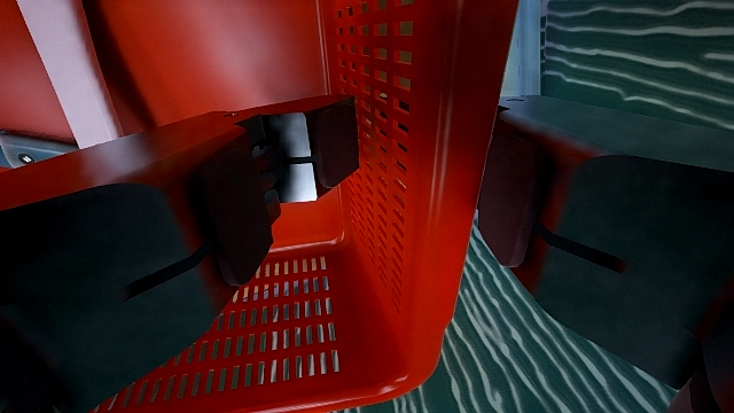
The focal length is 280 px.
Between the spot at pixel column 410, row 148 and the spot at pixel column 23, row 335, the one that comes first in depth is the spot at pixel column 23, row 335.
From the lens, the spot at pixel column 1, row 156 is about 15.2 cm away.
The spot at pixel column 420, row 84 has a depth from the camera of 7.8 cm.
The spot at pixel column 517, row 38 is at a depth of 23.7 cm.
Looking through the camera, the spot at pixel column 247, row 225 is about 6.7 cm away.
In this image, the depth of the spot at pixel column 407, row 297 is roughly 12.6 cm.
